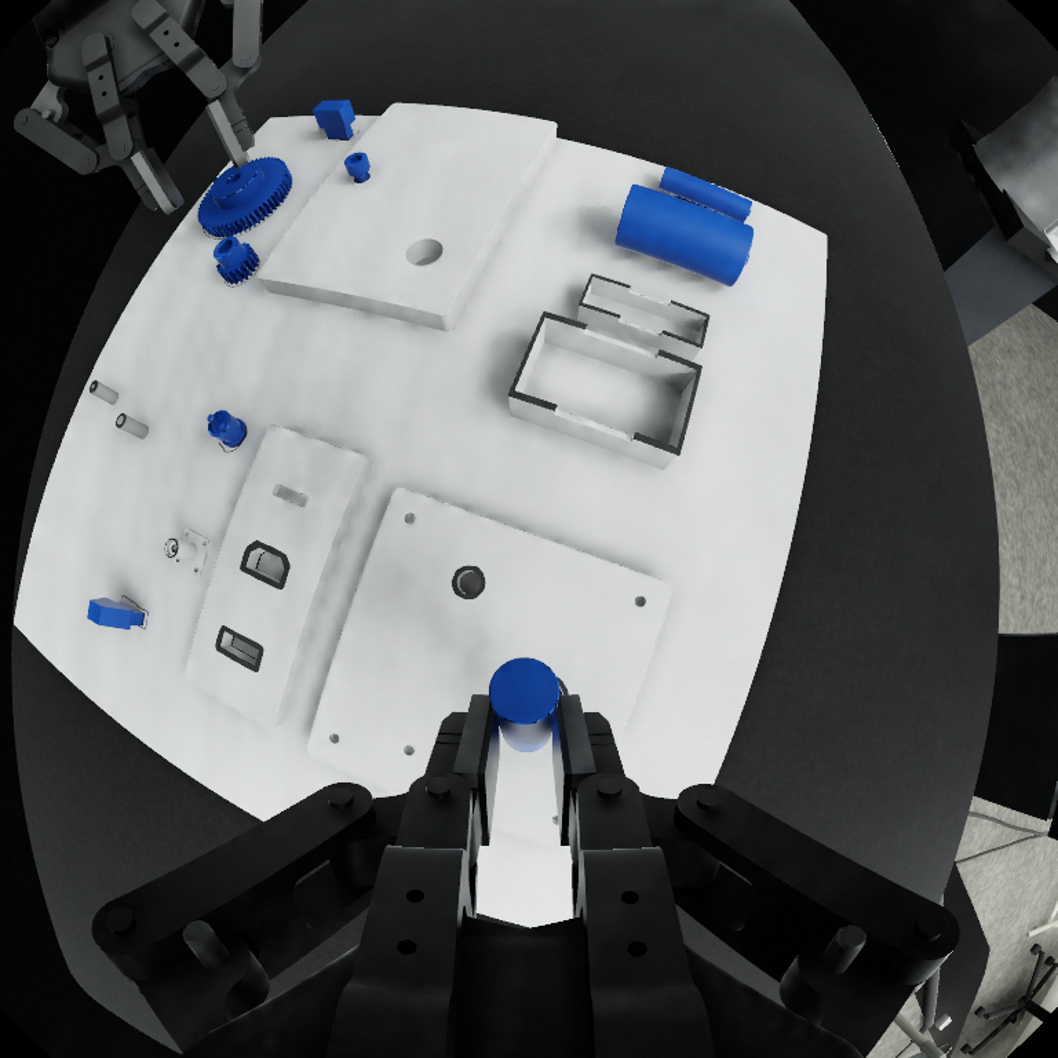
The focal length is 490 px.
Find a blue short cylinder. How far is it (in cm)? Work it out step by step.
Location: (531, 679)
Endpoints: (492, 704), (557, 704)
Apparent size = 557 - 492 = 65 px
True size ~ 1.5 cm
Distance = focal length * true size / apparent size = 490 * 1.5 / 65 = 11.3 cm
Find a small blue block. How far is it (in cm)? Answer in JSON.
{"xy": [127, 617], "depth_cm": 16.7}
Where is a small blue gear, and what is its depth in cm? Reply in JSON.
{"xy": [245, 259], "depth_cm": 19.8}
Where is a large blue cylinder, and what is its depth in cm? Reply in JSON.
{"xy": [677, 245], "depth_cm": 18.4}
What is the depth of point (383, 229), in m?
0.20
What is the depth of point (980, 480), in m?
0.20
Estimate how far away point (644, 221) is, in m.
0.18
